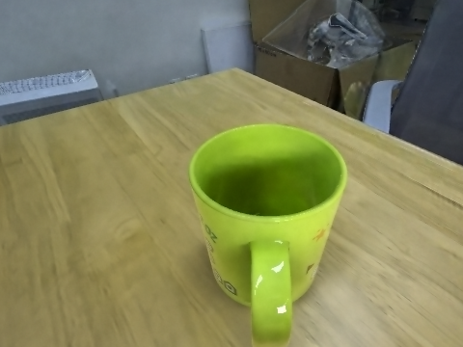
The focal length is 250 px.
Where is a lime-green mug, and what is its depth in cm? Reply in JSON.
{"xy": [268, 198], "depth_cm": 21.1}
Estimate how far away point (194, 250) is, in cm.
20.8
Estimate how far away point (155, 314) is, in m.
0.17
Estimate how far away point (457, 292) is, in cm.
18.1
